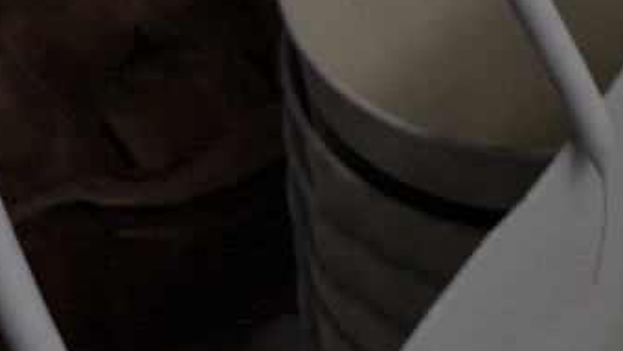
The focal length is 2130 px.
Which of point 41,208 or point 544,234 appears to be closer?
point 544,234

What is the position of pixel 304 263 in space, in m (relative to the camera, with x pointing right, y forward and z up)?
(-0.001, 0.399, -0.017)

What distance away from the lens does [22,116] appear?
19.23 inches

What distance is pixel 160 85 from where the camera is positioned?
21.36 inches

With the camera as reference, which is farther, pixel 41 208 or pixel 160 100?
pixel 160 100

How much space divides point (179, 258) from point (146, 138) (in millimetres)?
53

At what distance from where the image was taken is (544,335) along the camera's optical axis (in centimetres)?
27.3

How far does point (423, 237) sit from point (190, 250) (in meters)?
0.15

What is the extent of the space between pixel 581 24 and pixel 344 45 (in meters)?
0.05

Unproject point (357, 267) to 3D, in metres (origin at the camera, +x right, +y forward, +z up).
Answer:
(0.008, 0.370, -0.016)

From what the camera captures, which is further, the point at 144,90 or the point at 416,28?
the point at 144,90

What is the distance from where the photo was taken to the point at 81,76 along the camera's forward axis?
21.43 inches

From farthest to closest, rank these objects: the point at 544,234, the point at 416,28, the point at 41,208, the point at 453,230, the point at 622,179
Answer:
1. the point at 41,208
2. the point at 416,28
3. the point at 453,230
4. the point at 622,179
5. the point at 544,234

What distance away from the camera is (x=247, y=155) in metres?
0.47

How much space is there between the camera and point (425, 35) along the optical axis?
411 millimetres

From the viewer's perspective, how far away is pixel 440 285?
0.35 meters

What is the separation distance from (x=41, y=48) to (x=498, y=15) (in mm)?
162

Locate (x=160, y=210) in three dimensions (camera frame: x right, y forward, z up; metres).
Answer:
(-0.035, 0.497, -0.008)

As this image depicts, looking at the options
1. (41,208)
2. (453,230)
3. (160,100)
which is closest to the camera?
(453,230)

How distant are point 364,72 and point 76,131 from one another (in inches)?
4.54

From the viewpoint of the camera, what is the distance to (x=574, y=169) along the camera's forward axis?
252 mm

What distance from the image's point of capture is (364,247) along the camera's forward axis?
36.0 centimetres

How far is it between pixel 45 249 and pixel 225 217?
41 millimetres
